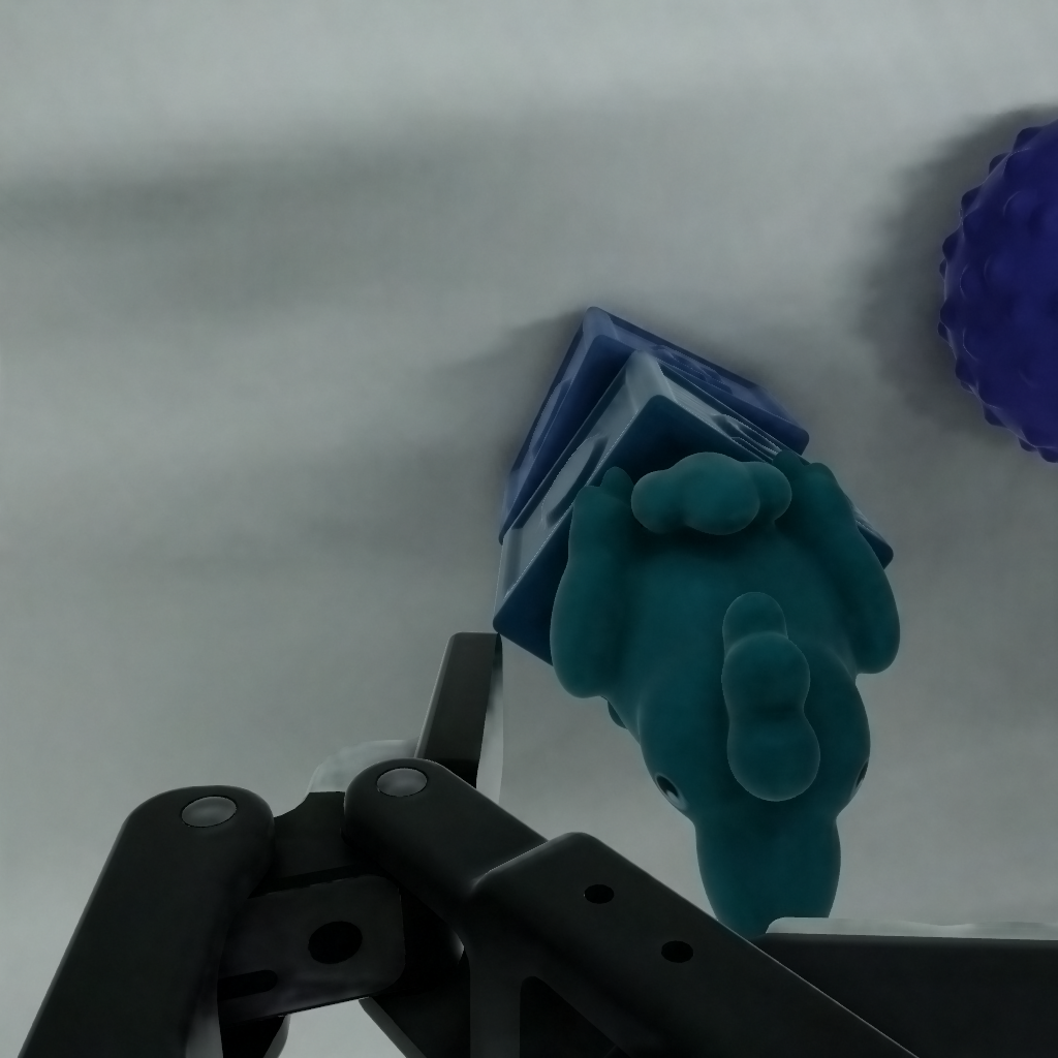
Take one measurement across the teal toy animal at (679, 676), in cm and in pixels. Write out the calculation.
Actual size: about 5.0 cm
Edges: (550, 650), (866, 714)
Size in pixels = sqrt((866 - 550)^2 + (714 - 650)^2) = 322 px
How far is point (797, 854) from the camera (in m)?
0.151
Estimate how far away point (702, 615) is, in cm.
16.6
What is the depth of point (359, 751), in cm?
13.1
